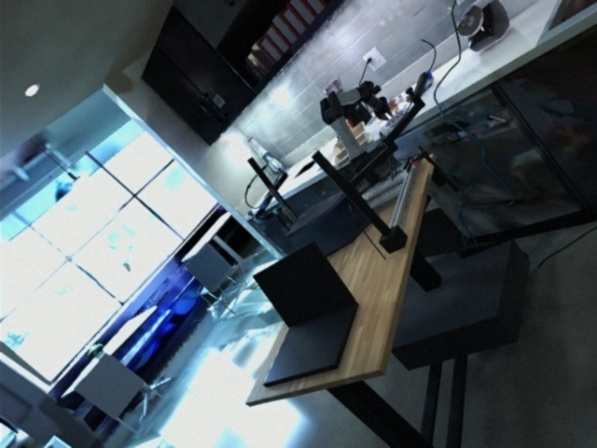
<question>Which is closest to the camera between the laptop at (314, 311) and the wall cupboard door at (173, 39)? Format: JSON</question>
<answer>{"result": "laptop"}</answer>
<question>Is the grey round disc at (465, 27) at less than 3 metres from the camera? Format: JSON</question>
<answer>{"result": true}</answer>
<question>Which of the dark glossy panel at (535, 191) and the point at (369, 149) is at the front, depth-wise? Format: JSON</question>
<answer>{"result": "dark glossy panel at (535, 191)"}</answer>
<question>Estimate depth: the point at (223, 18). Report lengths in m. Format: JSON</question>
<answer>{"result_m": 2.54}</answer>
